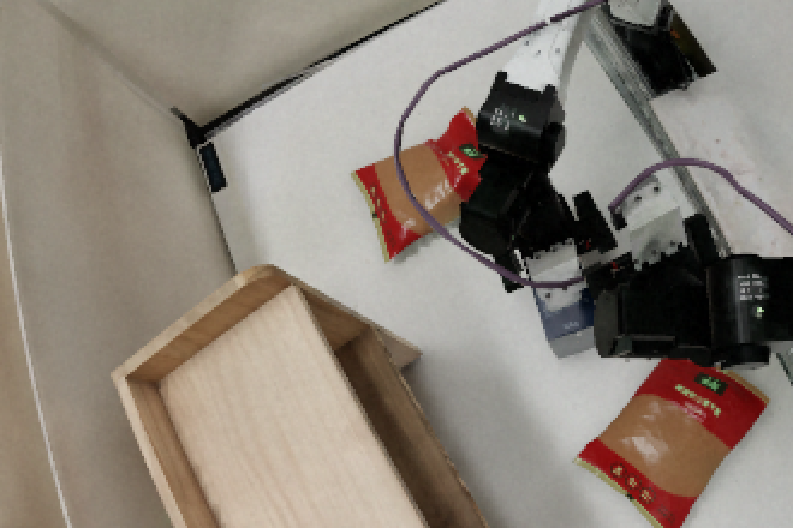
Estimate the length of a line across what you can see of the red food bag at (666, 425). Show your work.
Real span ~ 15.2 cm
Endpoints: (632, 398), (717, 467)
Span in pixels = sqrt((717 - 632)**2 + (467 - 398)**2) = 109 px
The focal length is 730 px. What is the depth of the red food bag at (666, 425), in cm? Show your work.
Distance = focal length * real span / span in pixels = 730 * 15.2 / 109 = 101.8 cm
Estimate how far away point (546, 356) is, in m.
1.07
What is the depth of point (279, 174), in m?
1.22
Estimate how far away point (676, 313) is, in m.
0.57
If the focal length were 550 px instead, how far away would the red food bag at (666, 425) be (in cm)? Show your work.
Distance = focal length * real span / span in pixels = 550 * 15.2 / 109 = 76.7 cm
